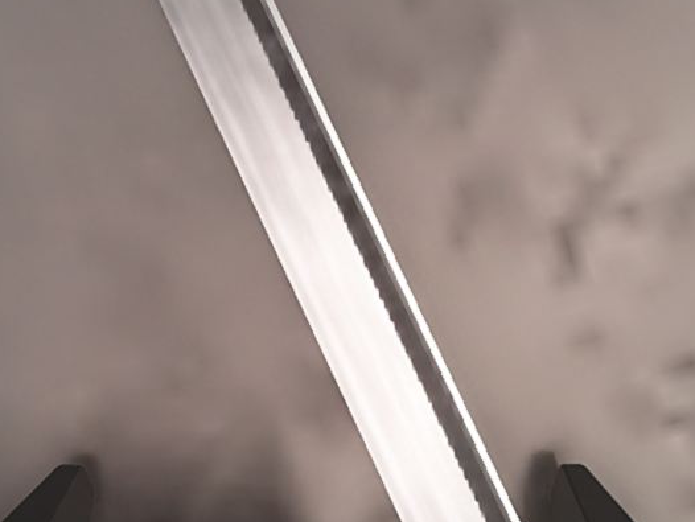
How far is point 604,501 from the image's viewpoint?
9.8cm

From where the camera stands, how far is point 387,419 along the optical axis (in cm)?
11.5

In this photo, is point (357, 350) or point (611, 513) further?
point (357, 350)

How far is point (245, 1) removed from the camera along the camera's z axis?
0.121 meters

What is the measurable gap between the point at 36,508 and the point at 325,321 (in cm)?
5.8

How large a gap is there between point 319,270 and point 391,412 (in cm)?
3.1

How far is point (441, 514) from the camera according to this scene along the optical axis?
11.4 cm

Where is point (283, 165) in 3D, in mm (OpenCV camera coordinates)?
(-13, -19, 119)

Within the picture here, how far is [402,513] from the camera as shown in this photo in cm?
11.4

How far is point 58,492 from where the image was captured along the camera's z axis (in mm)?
100

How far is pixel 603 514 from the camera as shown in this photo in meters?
0.095

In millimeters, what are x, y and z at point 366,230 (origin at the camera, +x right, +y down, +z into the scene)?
(4, -6, 118)

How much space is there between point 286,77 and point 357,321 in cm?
5.1

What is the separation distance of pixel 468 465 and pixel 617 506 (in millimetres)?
27

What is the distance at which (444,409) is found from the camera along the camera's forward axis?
11.5 cm

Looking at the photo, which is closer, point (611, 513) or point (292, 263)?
point (611, 513)

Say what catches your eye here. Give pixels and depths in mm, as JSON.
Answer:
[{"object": "silver metal angle strip", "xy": [227, 60], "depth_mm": 121}]
